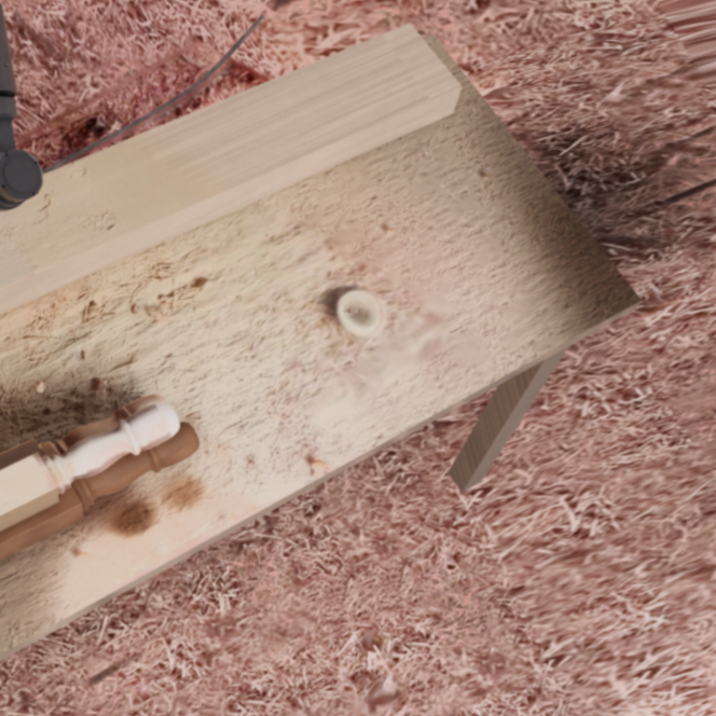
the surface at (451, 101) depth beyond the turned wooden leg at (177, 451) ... 0.43 m
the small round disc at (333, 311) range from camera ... 2.34 m
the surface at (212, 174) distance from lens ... 2.34 m
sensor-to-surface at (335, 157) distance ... 2.47 m
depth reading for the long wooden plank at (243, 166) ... 2.36 m
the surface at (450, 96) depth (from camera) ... 2.53 m
